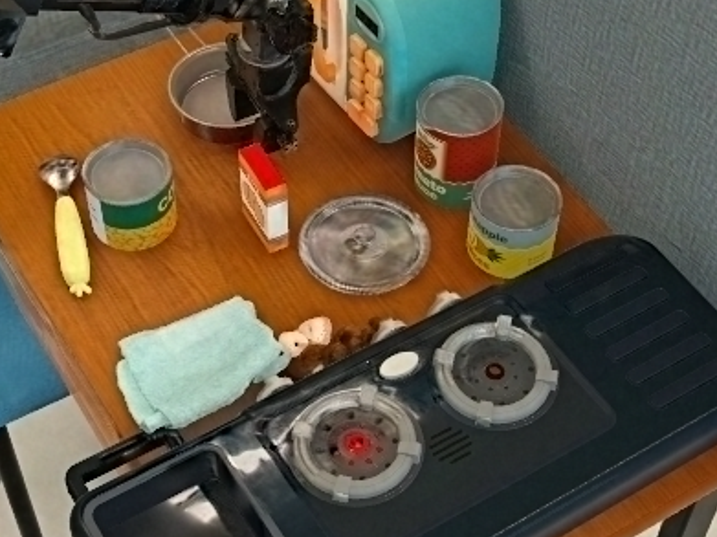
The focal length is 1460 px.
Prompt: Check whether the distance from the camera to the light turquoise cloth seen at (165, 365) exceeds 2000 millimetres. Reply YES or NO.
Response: NO.

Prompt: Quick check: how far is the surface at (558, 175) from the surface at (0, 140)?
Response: Approx. 452 millimetres.

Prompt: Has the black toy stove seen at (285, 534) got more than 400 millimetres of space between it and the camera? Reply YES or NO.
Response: YES.

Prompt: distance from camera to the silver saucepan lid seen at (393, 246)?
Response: Approx. 1125 millimetres.

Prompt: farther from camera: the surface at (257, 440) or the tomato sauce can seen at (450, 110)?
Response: The tomato sauce can seen at (450, 110).

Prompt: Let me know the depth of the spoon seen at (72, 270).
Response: Approx. 1091 millimetres.

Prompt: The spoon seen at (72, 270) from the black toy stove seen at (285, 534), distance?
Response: Approx. 289 millimetres.

